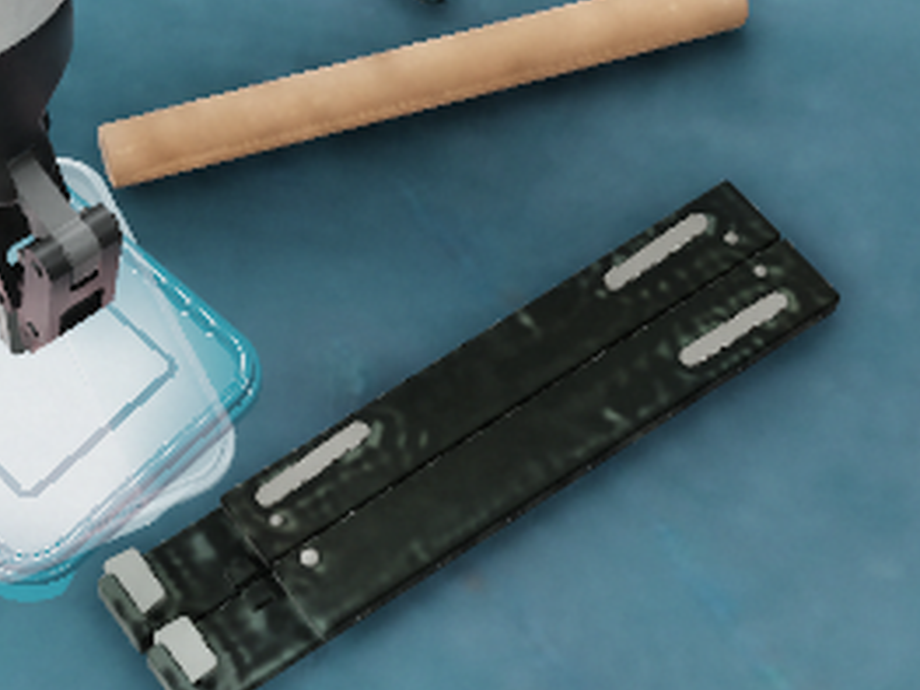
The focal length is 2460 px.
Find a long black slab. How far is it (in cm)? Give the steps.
Location: (260, 569)
Edges: (139, 652), (787, 239)
Span in pixels = sqrt((787 - 139)^2 + (652 - 239)^2) = 768 px
Actual span ≈ 27.4 cm
Distance = focal length * actual span / span in pixels = 2460 * 27.4 / 768 = 87.8 cm
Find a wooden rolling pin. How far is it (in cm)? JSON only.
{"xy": [271, 113], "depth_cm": 91.2}
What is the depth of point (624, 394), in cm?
84.6
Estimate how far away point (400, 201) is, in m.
0.913
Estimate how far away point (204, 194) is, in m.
0.921
